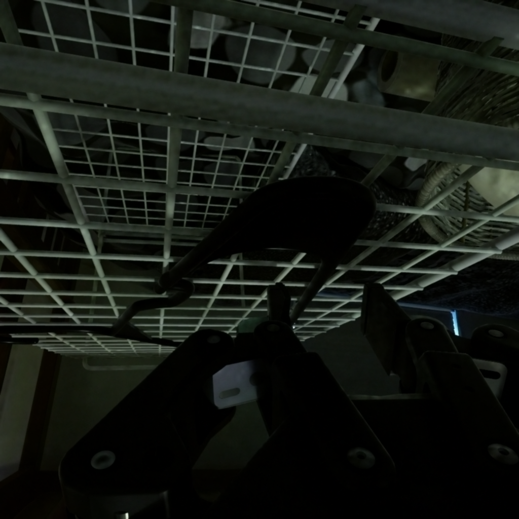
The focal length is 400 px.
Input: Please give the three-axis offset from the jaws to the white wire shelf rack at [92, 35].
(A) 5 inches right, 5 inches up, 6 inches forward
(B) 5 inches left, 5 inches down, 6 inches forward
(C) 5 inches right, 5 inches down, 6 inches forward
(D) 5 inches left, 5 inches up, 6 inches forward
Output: (D) 5 inches left, 5 inches up, 6 inches forward
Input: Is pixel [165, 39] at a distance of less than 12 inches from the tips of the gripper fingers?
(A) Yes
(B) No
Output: (B) No
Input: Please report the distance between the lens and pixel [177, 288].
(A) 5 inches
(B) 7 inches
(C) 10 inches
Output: (B) 7 inches
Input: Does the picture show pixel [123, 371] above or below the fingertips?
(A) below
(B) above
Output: (A) below
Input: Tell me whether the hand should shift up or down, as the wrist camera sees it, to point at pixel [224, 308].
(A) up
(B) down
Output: (B) down
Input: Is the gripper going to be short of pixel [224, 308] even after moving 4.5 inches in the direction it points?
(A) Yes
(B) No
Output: (B) No
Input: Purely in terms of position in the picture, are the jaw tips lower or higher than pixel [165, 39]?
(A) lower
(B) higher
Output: (A) lower
